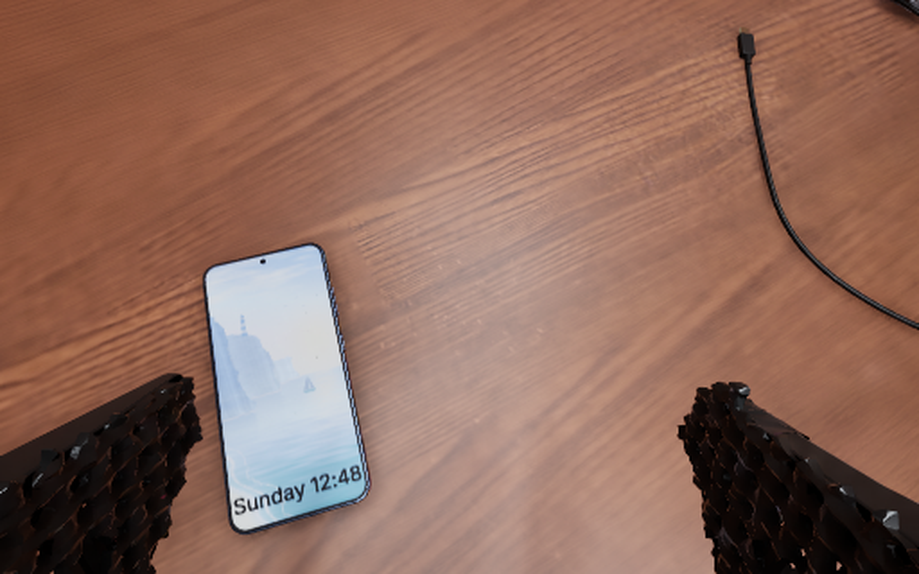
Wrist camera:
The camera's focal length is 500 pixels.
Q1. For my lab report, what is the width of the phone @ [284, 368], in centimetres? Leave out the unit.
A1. 7.6

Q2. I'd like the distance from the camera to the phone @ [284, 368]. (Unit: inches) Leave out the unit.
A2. 11.4

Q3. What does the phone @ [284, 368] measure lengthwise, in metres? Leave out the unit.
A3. 0.158

